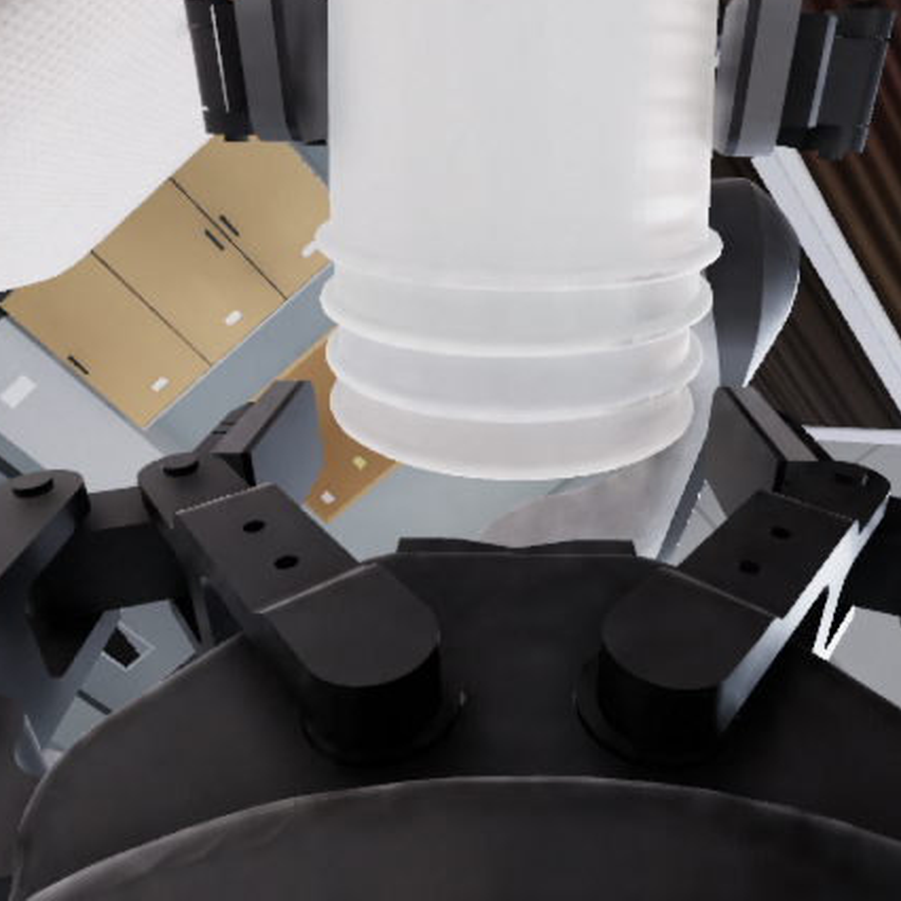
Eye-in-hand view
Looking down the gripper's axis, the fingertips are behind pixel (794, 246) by 0.195 m.
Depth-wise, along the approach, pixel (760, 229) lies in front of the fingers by 0.183 m.
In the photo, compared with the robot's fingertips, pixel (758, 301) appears higher.
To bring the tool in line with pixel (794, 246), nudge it right.
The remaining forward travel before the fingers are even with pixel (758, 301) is 0.172 m.
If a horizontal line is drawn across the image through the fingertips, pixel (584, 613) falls below it.
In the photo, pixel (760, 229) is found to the right of the gripper.
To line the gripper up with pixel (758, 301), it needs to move 0.115 m right.
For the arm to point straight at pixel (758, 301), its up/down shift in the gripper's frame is 0.018 m down.
